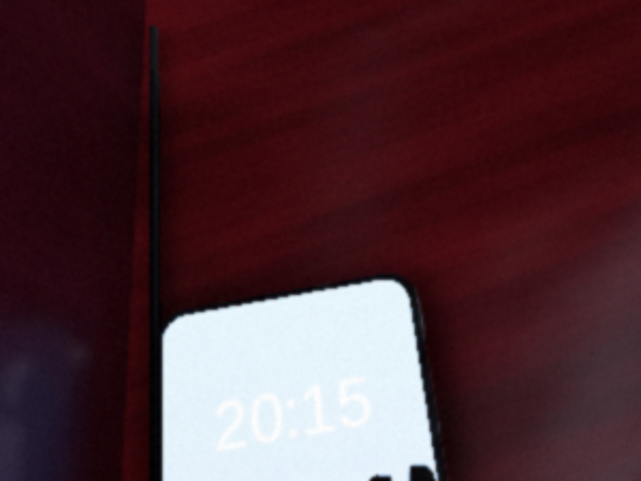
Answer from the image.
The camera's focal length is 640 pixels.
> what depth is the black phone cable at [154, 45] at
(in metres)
0.241 metres, roughly.
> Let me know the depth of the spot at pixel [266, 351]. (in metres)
It's about 0.182 metres away.
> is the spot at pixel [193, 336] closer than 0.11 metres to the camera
no
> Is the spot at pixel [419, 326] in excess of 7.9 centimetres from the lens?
yes
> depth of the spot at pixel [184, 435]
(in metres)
About 0.179 metres.
